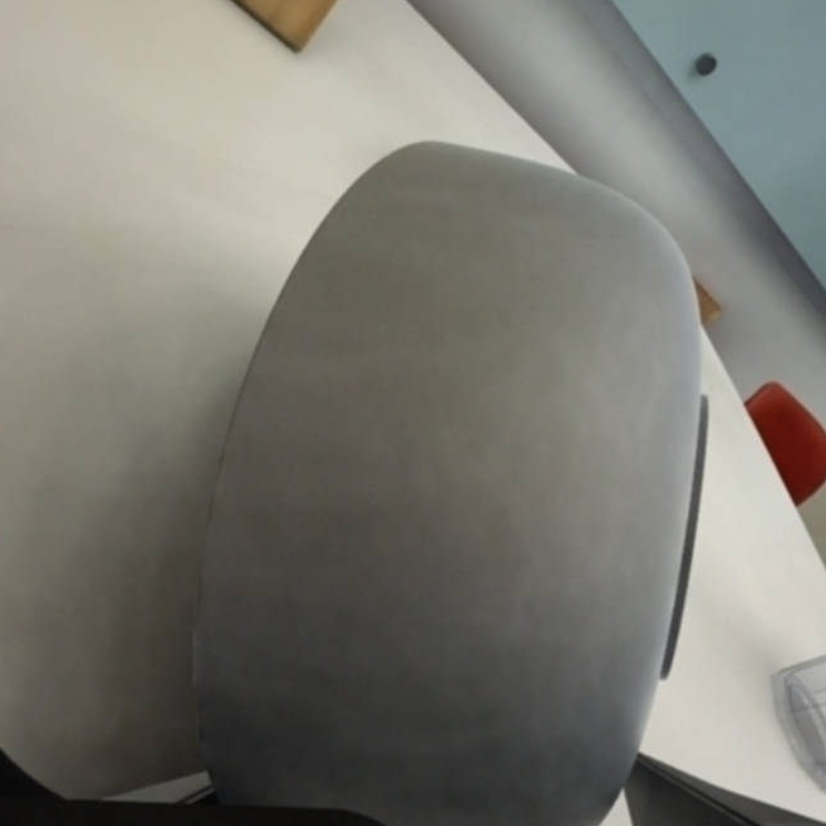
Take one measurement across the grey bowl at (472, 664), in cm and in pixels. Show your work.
Real size ≈ 7.7 cm
Edges: (220, 458), (693, 553)
Size in the image = sqrt((693 - 220)^2 + (553 - 458)^2) = 482 px
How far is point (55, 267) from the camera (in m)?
0.18
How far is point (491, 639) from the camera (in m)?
0.08
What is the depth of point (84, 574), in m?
0.14
